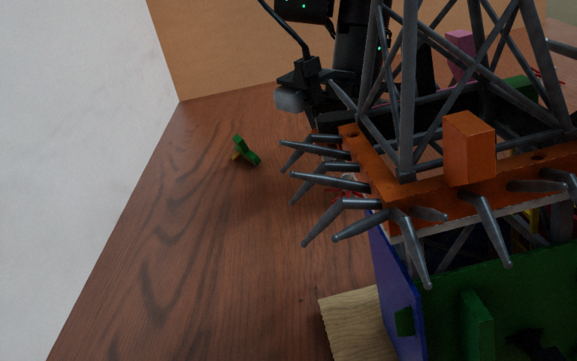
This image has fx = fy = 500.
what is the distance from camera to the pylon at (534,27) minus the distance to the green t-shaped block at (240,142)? -49.8 cm
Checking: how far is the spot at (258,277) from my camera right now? 52.2 cm
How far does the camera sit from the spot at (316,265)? 51.9 cm
